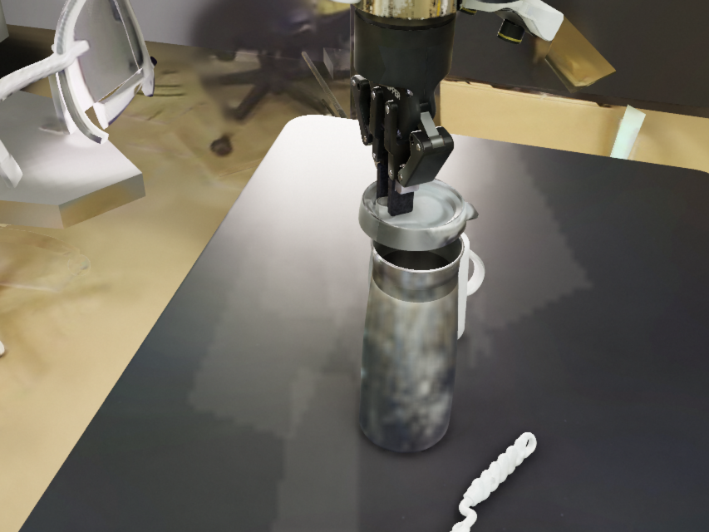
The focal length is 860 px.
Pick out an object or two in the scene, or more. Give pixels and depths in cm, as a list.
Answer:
- silver flask (394, 413): 83.1 cm
- white twisted stick (479, 485): 81.3 cm

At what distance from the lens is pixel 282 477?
33.12 inches

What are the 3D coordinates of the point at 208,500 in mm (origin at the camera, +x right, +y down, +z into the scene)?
(-138, 222, 819)

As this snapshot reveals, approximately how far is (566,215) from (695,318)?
24.4cm

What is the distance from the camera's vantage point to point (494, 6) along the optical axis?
622 millimetres

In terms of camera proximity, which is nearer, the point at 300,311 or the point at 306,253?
the point at 300,311

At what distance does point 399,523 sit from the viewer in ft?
2.631

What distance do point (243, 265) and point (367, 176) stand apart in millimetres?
271

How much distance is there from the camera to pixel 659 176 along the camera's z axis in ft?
4.239

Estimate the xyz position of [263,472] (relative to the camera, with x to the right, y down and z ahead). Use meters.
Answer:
(-0.089, 0.202, 0.846)

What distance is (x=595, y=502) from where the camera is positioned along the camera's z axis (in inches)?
32.42

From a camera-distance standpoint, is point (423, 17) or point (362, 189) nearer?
point (423, 17)

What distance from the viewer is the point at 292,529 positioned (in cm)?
79.6

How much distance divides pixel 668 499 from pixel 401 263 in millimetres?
344

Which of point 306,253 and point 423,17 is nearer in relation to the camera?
point 423,17

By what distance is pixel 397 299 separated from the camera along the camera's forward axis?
75.4 centimetres

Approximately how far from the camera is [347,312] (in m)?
1.034

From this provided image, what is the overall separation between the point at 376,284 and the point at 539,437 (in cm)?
26.2
